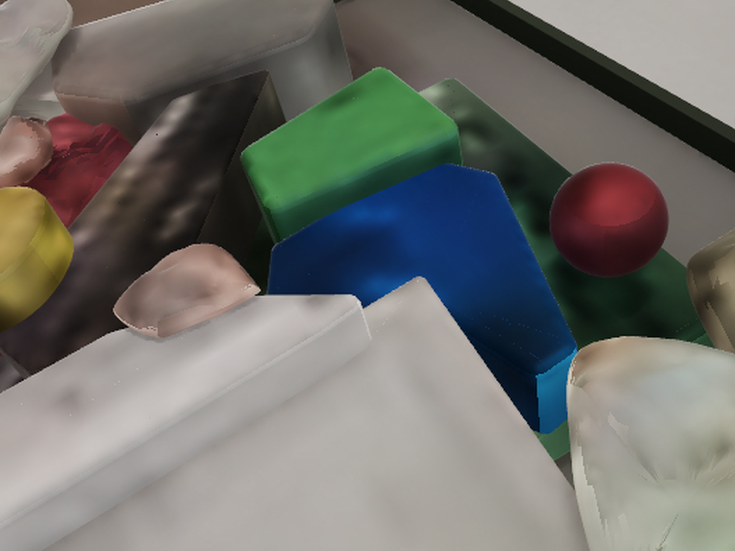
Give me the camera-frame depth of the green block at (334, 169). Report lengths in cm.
Roughly 21.4 cm
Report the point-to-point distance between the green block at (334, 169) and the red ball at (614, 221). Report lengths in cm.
Roughly 6.9 cm
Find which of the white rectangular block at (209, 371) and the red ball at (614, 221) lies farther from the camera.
The red ball
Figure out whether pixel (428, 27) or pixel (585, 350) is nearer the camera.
Pixel (585, 350)
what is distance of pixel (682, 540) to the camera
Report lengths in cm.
Roughly 11.8 cm
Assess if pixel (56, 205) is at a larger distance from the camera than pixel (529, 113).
No
